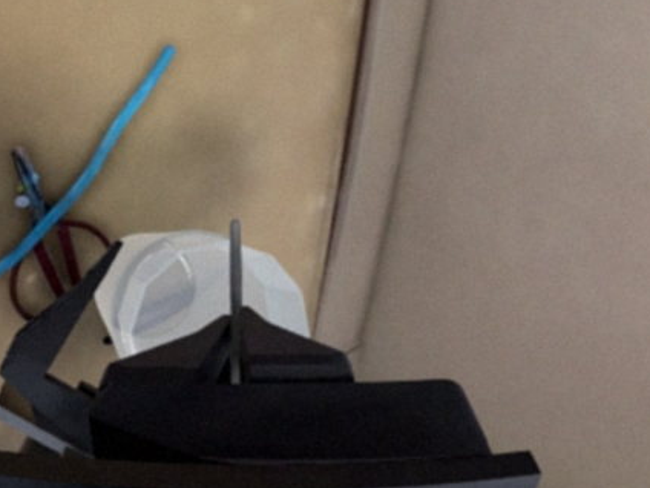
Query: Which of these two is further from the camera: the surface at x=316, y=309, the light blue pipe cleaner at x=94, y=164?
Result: surface at x=316, y=309
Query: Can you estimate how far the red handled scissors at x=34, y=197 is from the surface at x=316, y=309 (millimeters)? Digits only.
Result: 347
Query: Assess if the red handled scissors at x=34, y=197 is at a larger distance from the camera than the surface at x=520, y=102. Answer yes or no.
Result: no
